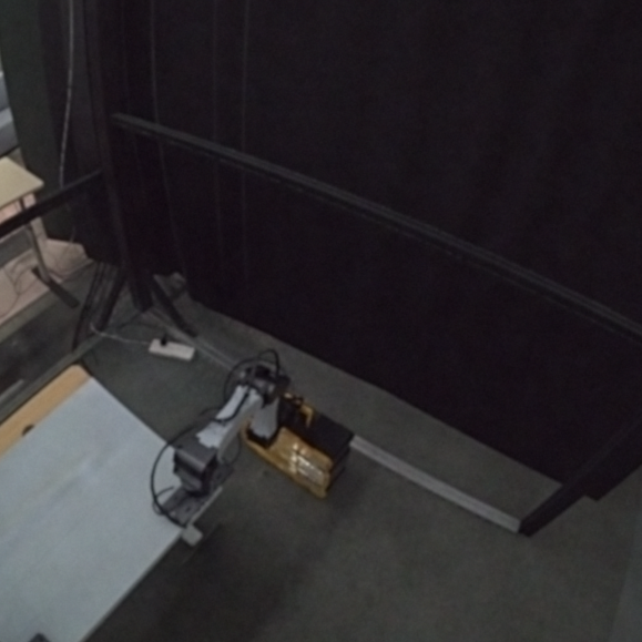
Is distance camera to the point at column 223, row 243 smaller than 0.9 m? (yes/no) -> no
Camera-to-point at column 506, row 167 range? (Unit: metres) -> 1.06 m
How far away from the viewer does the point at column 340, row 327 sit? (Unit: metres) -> 1.84 m
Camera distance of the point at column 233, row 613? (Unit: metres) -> 1.26 m
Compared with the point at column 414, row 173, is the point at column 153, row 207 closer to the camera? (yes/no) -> no
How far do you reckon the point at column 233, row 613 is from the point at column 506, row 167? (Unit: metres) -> 1.63 m
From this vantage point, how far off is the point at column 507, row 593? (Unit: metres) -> 1.33 m
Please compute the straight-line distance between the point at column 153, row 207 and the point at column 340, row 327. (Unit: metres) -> 1.10 m
